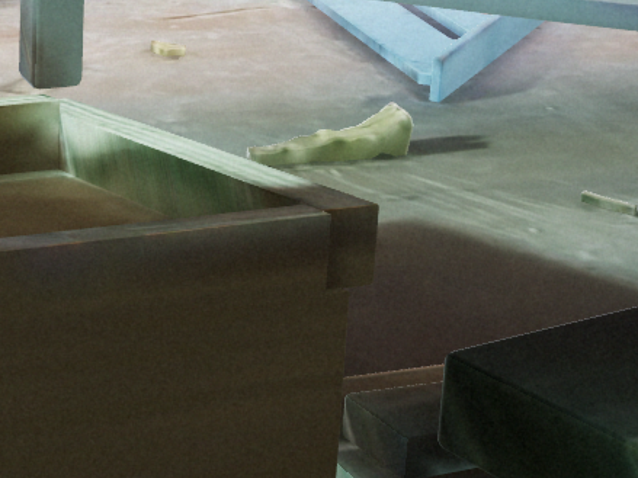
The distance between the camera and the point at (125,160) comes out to 68 centimetres.
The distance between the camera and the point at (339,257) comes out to 58 centimetres.
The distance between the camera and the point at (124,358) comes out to 56 centimetres.
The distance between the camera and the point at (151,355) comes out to 56 centimetres.
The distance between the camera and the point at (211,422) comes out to 58 centimetres.
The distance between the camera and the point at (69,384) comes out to 56 centimetres.
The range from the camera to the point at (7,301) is 54 centimetres.
